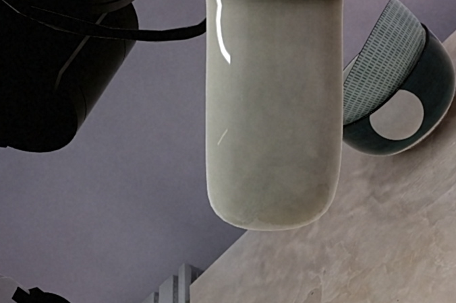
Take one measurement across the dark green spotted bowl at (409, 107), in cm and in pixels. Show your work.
Actual size: about 10.1 cm
Edge pixels: (369, 155), (447, 51)
Size in the image = sqrt((447 - 369)^2 + (155 - 51)^2) = 130 px
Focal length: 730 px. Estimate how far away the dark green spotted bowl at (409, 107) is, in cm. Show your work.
Depth = focal length * actual size / size in the image = 730 * 10.1 / 130 = 56.7 cm
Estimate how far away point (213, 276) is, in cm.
71.9
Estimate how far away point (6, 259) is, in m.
0.761
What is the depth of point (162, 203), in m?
0.765
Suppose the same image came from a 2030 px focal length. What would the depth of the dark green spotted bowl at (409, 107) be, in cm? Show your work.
Depth = focal length * actual size / size in the image = 2030 * 10.1 / 130 = 157.7 cm
